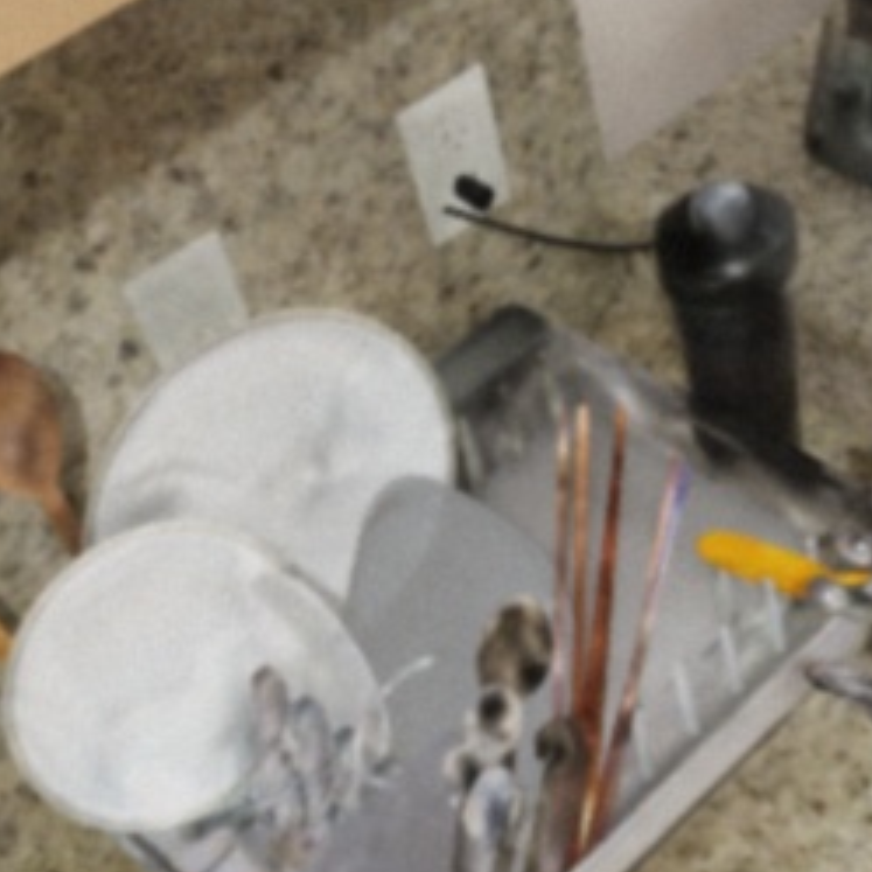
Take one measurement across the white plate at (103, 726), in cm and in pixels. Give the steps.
True size ~ 18.9 cm
Opposite edges: (115, 829), (164, 522)
Size in the image = sqrt((164 - 115)**2 + (829 - 522)**2) = 311 px
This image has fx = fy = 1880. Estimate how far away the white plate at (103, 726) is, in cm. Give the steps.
Distance from the camera = focal length * true size / size in the image = 1880 * 18.9 / 311 = 114.3 cm
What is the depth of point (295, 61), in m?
1.17
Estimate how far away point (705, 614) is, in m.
1.25
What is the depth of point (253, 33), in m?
1.14
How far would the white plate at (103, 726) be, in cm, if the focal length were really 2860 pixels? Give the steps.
Distance from the camera = focal length * true size / size in the image = 2860 * 18.9 / 311 = 173.8 cm
